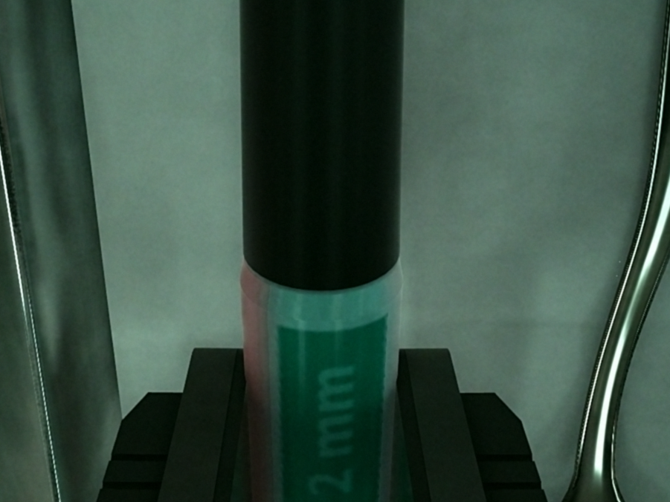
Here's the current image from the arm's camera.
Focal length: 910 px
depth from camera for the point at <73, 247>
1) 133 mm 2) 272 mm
1
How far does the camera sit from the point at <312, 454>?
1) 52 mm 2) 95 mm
2
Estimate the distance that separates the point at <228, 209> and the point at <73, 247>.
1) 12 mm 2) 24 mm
2
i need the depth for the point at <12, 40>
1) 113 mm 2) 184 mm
1
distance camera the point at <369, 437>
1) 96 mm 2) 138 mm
1
